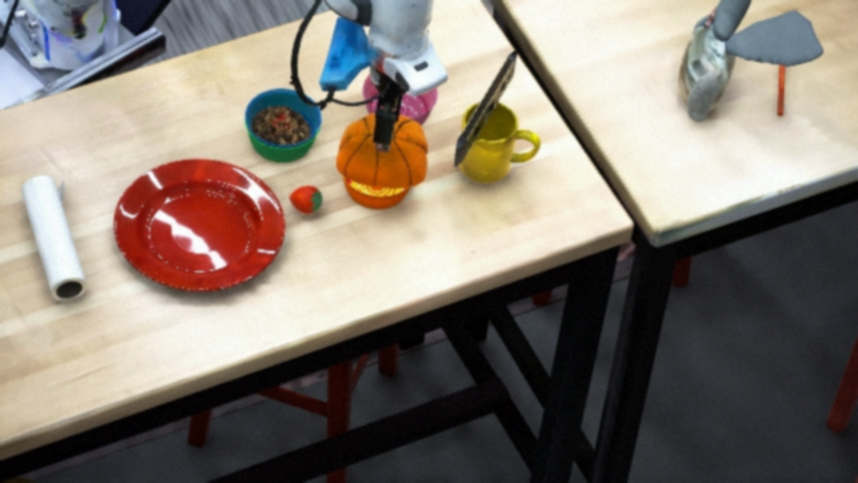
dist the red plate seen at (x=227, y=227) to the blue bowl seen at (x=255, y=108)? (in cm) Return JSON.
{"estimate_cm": 22}
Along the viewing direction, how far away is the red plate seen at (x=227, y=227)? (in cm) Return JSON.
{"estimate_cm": 430}
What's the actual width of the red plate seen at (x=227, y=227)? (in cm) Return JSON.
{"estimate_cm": 26}
